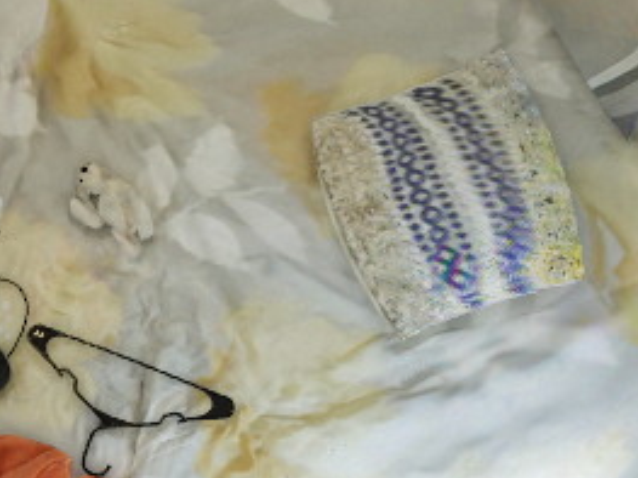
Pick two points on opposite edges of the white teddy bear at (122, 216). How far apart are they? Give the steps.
Actual size ≈ 17.7 cm
Endpoints: (76, 184), (150, 236)
Size in the image = √((150 - 76)² + (236 - 184)²) = 90 px
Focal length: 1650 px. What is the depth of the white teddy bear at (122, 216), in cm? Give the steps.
Depth = focal length × actual size / size in the image = 1650 × 17.7 / 90 = 324.5 cm
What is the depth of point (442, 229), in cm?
315.0
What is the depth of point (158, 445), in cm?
306.9
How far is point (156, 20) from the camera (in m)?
3.38
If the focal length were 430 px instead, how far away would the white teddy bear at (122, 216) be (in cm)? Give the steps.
Depth = focal length × actual size / size in the image = 430 × 17.7 / 90 = 84.6 cm
